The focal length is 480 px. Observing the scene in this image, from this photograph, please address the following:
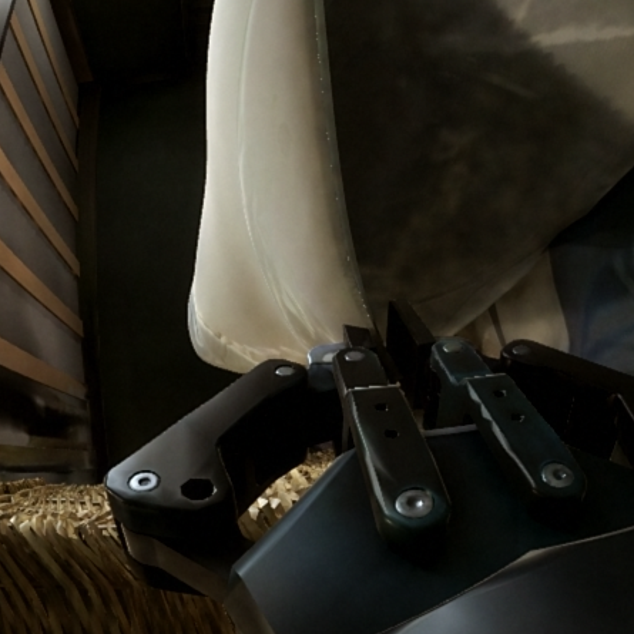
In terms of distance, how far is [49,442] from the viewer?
1.144 m

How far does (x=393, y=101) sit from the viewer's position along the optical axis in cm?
25.9

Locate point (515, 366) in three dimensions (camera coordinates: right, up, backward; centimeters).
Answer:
(5.1, -1.4, -12.0)

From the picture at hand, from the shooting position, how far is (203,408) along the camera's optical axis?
0.336 feet

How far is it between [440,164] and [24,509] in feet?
1.528

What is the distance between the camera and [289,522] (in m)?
0.077

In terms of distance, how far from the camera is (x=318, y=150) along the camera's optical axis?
154 mm

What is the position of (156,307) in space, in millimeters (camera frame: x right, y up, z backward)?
(-611, 28, -1780)

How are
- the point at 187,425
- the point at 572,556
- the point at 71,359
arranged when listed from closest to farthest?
the point at 572,556, the point at 187,425, the point at 71,359

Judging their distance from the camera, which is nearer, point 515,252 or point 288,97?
point 288,97

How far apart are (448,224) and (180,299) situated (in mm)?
1637

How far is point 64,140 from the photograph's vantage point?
1.626m

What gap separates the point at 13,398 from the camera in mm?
966

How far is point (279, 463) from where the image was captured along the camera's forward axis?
0.392 ft

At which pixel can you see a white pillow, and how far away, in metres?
(257,83), 0.183 metres

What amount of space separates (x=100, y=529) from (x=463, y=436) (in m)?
0.260

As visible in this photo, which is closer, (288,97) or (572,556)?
(572,556)

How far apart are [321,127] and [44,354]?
133.6 cm
